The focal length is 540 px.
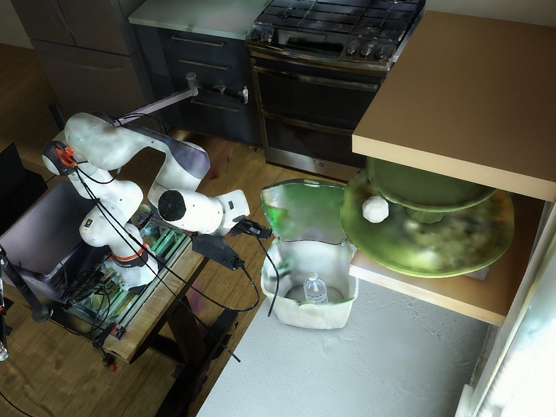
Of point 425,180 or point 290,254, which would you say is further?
point 290,254

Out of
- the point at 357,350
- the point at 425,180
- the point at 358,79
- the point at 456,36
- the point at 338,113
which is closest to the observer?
the point at 425,180

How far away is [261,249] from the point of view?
9.800 ft

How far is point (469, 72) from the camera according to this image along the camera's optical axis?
93.8cm

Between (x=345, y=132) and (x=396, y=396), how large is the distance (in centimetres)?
166.2

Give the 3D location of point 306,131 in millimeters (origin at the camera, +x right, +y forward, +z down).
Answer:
(158, 3025, -428)

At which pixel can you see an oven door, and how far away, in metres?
(272, 78), 2.841 metres

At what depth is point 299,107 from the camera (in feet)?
9.572

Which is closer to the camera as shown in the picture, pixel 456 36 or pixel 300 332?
pixel 456 36

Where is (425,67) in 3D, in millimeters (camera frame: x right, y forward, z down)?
(255, 959, -244)

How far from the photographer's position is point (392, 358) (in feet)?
5.065

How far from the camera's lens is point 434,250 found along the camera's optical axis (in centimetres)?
99.2

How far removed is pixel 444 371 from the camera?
150.7 cm

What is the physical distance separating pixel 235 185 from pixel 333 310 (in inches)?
75.87

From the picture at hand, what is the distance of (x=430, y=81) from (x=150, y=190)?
0.650 m

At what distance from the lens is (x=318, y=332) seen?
161.5 cm

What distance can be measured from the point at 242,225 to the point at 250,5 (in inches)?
80.38

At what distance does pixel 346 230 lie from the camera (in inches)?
40.58
